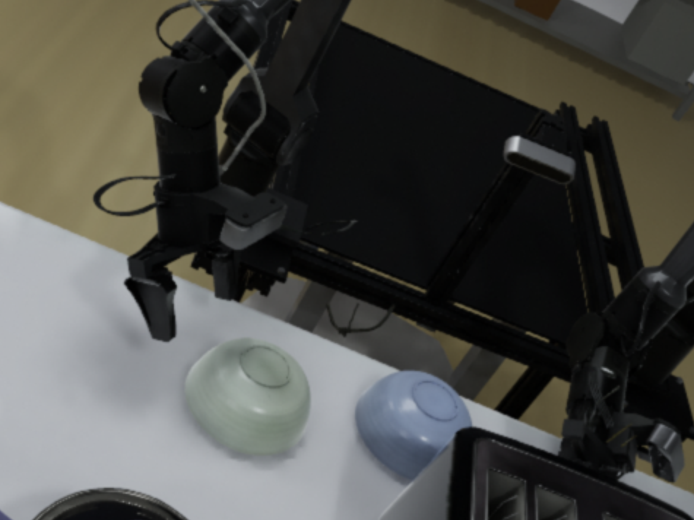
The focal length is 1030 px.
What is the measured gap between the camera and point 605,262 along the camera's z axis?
163.1 cm

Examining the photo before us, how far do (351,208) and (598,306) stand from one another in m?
0.395

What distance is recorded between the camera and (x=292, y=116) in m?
1.171

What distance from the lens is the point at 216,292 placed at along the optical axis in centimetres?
106.0

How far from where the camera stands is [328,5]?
3.596ft

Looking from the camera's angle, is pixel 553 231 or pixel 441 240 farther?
pixel 553 231

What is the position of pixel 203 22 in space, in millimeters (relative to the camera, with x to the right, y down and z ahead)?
(-130, -216, 931)

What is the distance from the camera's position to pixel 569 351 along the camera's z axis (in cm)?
114.4

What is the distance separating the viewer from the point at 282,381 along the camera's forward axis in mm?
1002

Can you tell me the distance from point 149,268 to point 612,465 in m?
0.502

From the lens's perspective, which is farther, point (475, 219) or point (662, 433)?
point (475, 219)

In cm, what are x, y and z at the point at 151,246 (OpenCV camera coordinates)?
(-18.6, -1.3, 97.2)

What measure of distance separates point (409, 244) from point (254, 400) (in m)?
0.554

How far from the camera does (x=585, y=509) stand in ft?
2.899

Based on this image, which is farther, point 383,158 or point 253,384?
point 383,158

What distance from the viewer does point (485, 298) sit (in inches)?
57.62

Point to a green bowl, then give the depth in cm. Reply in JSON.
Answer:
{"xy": [256, 395], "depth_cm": 98.3}

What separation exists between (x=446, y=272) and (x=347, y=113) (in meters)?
0.412
